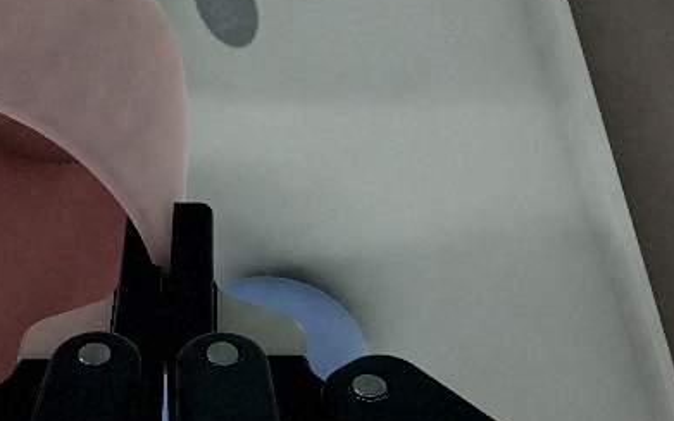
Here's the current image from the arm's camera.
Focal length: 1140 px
how far away is the spot at pixel column 602, row 316 from the camera in this shot
(A) 138.8 cm
(B) 283.9 cm
(C) 33.2 cm
(D) 67.9 cm
Answer: C
Find the depth of the spot at pixel column 207, row 111.
(A) 56.2 cm
(B) 29.8 cm
Answer: B
depth from camera for the spot at pixel column 278, row 183
(A) 7.6 cm
(B) 62.4 cm
(C) 15.3 cm
(D) 30.9 cm
Answer: D
Depth to the spot at pixel column 352, row 199, please.
(A) 31.2 cm
(B) 9.6 cm
(C) 21.1 cm
(D) 14.3 cm
Answer: A
